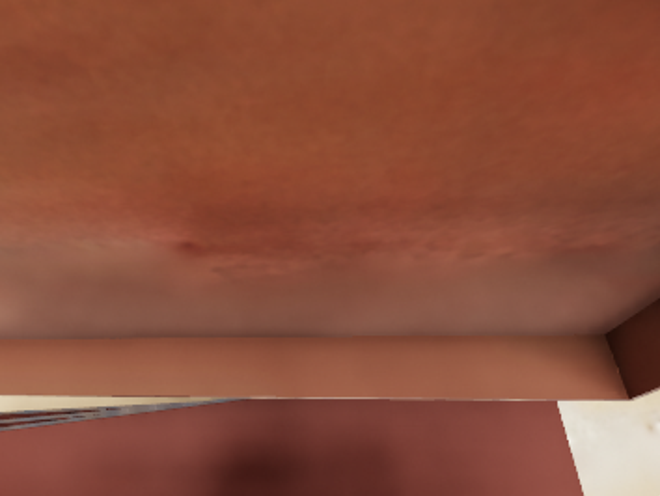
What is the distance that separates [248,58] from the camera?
0.311 ft

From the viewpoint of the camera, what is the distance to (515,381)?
0.234 meters

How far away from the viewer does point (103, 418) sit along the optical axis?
0.739 ft

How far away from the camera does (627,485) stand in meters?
0.390

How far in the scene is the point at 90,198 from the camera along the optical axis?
12.8cm

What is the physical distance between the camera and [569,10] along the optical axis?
96mm

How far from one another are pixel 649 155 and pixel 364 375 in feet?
0.447

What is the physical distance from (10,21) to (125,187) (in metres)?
0.053

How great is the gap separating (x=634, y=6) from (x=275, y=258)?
0.357ft

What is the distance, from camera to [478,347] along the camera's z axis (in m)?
0.240

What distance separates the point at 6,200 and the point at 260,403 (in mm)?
160

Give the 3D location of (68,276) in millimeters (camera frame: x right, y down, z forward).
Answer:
(-100, 11, 167)

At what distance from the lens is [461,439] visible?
262 mm

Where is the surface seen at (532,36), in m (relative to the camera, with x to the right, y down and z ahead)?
(0.034, -0.039, 0.100)

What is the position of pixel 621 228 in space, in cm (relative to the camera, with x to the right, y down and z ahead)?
(8.0, -0.6, 16.6)

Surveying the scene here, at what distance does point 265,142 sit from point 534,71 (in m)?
0.056

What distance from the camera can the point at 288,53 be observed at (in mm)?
95

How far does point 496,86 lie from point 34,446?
0.243 m
